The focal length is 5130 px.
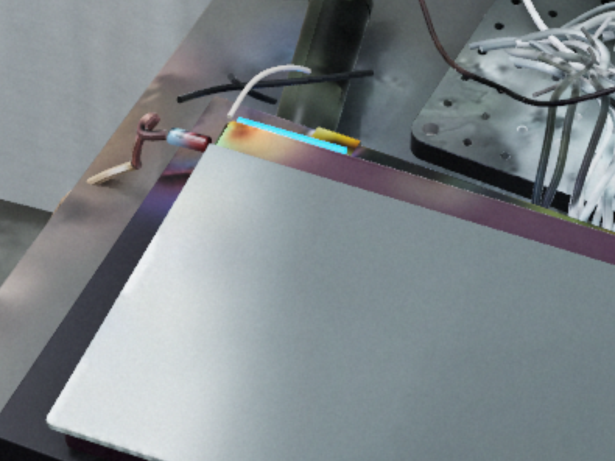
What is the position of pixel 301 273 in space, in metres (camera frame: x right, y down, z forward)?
(-0.004, 0.025, 2.947)

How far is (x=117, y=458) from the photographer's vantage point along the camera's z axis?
289.8 centimetres

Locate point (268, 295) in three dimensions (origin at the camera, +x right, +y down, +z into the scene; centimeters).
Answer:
(-2.2, 3.7, 293.5)

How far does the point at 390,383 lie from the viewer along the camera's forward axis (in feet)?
9.478

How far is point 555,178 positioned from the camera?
123.46 inches

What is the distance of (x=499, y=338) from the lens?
2.914 meters

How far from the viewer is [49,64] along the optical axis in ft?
14.095

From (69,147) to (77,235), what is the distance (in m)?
1.206

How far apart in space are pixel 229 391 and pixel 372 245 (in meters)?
0.141

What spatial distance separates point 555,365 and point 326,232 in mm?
164

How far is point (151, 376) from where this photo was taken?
289.0 cm

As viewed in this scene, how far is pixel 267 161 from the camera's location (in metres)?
3.009

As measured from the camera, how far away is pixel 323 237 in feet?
9.734

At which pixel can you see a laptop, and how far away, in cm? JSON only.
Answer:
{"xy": [349, 410], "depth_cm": 287.4}
